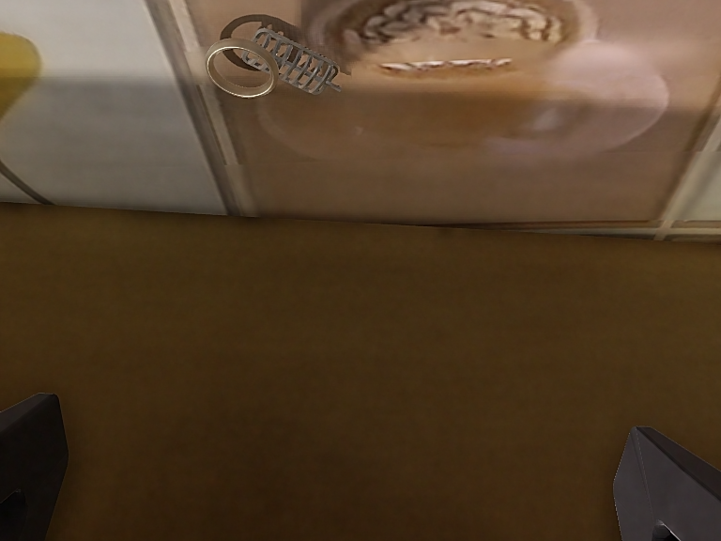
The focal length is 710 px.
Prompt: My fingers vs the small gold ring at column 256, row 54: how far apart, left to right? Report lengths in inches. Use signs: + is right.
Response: -0.6

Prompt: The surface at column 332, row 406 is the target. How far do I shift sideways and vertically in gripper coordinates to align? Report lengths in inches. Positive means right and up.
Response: [-0.1, -0.7]

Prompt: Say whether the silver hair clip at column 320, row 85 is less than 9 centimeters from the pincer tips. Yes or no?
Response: yes

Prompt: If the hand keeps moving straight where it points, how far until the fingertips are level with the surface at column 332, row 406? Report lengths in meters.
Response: 0.029

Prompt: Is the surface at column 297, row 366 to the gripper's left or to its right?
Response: left

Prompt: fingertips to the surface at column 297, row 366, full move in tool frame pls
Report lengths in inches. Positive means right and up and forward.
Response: [-0.5, -0.5, 1.4]

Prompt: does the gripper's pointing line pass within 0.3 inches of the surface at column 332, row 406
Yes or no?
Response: no

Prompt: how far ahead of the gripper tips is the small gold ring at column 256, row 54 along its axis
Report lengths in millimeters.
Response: 37

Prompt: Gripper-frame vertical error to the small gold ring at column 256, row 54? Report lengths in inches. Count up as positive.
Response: 2.0

